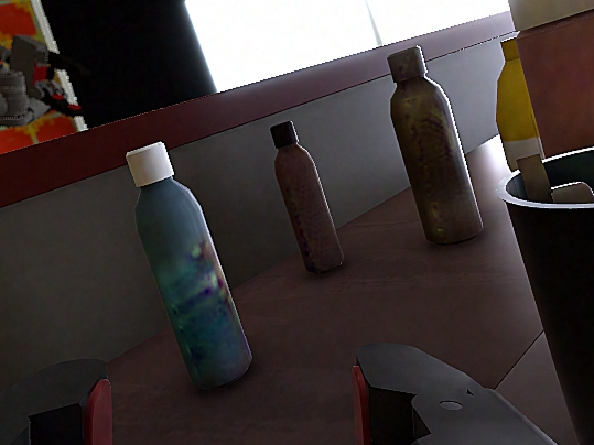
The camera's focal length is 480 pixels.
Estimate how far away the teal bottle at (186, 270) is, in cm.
32.0
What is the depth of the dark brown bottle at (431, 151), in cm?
42.5
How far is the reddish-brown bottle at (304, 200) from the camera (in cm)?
45.8
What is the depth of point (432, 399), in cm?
13.8
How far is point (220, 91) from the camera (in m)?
0.503
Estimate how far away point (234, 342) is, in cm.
32.4
